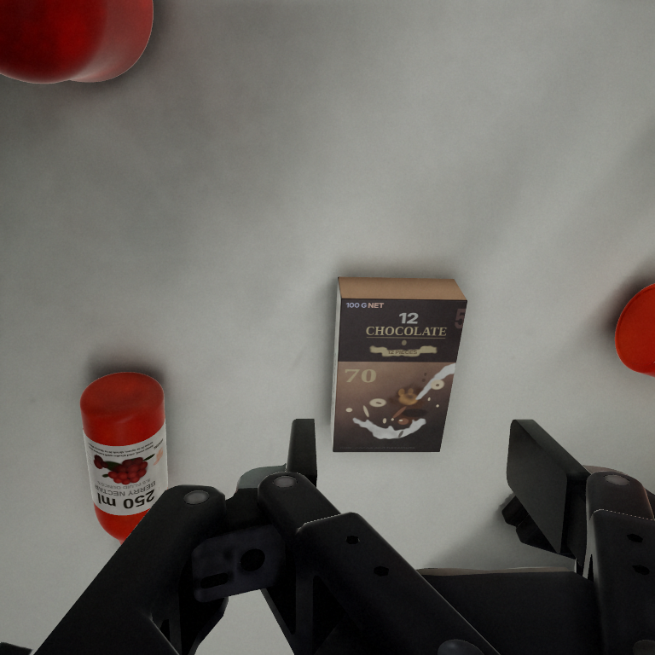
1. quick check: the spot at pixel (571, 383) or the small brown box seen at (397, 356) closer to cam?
small brown box seen at (397, 356)
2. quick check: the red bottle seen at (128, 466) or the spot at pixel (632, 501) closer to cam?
spot at pixel (632, 501)
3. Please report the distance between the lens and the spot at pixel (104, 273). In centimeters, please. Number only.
20.6
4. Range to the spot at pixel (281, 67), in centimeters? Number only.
17.4
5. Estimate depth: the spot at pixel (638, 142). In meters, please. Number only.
0.190
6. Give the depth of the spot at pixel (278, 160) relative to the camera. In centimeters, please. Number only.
18.8
